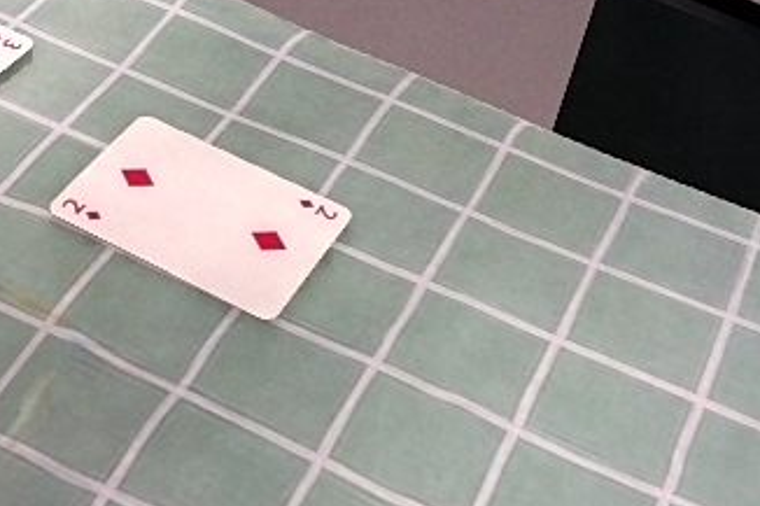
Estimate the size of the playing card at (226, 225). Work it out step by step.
Real span: about 8.6 cm
Opposite edges: (96, 159), (312, 268)
Apparent span = sqrt((312 - 96)^2 + (268 - 159)^2) = 242 px
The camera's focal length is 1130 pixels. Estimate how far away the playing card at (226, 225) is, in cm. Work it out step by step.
Depth = focal length * real span / apparent span = 1130 * 8.6 / 242 = 40.2 cm
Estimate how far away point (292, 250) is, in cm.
37.2
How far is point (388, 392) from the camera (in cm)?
34.3
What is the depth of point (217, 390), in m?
0.338
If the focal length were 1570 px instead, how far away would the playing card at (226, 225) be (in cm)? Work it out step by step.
Depth = focal length * real span / apparent span = 1570 * 8.6 / 242 = 55.8 cm
